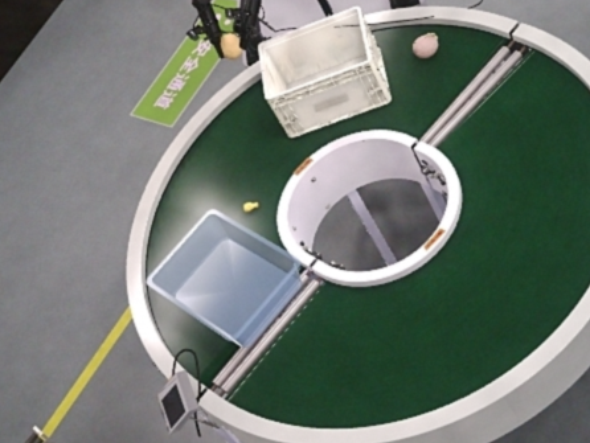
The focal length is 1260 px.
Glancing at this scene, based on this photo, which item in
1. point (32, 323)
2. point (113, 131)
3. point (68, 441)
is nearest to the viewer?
point (68, 441)

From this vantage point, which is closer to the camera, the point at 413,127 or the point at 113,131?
the point at 413,127

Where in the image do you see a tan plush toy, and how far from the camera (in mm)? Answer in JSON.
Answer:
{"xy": [228, 41], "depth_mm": 4590}

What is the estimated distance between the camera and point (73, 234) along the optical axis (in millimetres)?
5938

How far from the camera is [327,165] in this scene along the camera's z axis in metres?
4.478

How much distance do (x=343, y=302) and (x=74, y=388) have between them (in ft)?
5.780

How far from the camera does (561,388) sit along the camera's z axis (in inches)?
147.80

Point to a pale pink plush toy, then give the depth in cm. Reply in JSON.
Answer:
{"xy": [420, 44], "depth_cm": 452.0}

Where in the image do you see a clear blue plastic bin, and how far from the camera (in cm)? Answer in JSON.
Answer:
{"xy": [228, 282], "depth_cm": 431.4}

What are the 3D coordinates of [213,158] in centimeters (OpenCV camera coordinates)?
(-30.2, -23.6, 469.5)

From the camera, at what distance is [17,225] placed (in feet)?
20.086

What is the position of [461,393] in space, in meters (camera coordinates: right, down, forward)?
(0.490, 0.507, 3.727)

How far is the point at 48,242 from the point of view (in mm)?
5971

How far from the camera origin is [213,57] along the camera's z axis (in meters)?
6.292

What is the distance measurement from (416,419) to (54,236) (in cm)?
278.0

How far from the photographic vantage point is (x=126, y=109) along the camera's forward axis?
6318mm

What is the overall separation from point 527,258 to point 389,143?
725mm

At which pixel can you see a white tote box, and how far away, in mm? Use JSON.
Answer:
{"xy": [302, 72], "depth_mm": 4727}

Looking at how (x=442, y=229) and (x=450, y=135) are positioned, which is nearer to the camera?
(x=442, y=229)

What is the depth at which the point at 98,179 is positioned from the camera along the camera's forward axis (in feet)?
19.998

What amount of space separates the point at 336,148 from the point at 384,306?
2.259 ft

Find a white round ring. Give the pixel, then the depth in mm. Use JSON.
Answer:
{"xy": [379, 154], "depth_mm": 4466}
